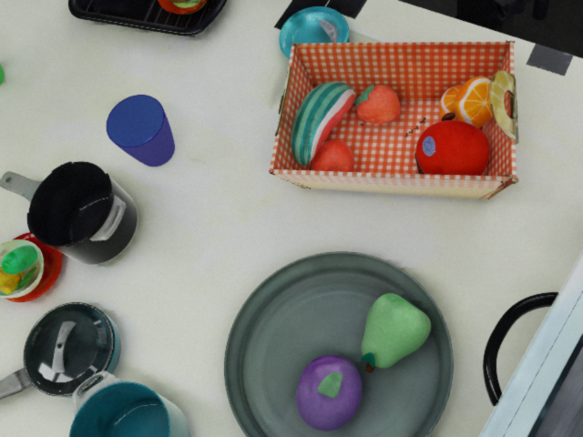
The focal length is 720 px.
Of the pot at (x=68, y=202) and the red plushie at (x=469, y=147), nearest the camera position is the red plushie.
The camera is separated from the cookware at (x=70, y=346) by 33.5 in.
The camera is separated from the blue cup at (x=143, y=122) by 38.3 in.
Judging by eye, point (x=500, y=216) is 33.6 in from the camera.
From the camera, the toy food at (x=12, y=281) is more distant than the purple plushie at (x=337, y=399) by 5.8 in.
